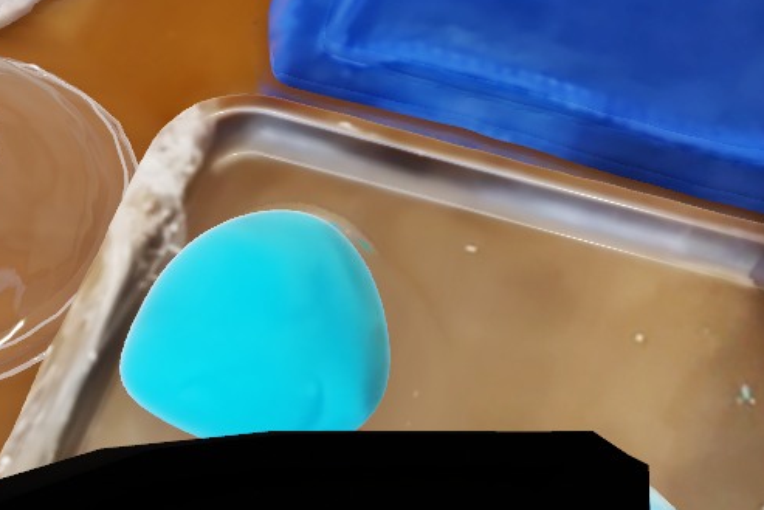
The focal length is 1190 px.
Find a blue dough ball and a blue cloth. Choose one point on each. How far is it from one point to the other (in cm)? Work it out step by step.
Blue dough ball: at (282, 323), depth ~ 23.6 cm
Blue cloth: at (715, 59), depth ~ 30.0 cm
Offset across the image ~ 11.5 cm
Depth offset = 30.0 - 23.6 = 6.4 cm
Distance = sqrt(offset across the image**2 + depth offset**2) = sqrt(11.5**2 + 6.4**2) = 13.2 cm
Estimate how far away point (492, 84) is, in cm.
29.7
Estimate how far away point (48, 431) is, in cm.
25.8
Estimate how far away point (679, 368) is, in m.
0.275
